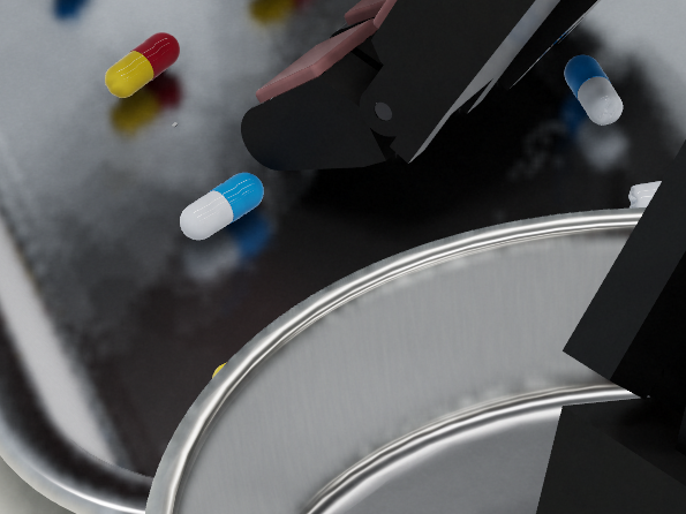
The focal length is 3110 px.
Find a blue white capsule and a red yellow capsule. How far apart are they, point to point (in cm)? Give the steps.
Blue white capsule: at (225, 212), depth ≈ 60.9 cm
Red yellow capsule: at (118, 81), depth ≈ 64.4 cm
Difference in the image plane ≈ 3.4 cm
Depth difference = 64.4 − 60.9 = 3.5 cm
Total distance = √(difference in the image plane² + depth difference²) = √(3.4² + 3.5²) = 4.9 cm
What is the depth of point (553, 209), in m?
0.613
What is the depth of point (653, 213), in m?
0.259
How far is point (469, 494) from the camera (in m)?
0.380
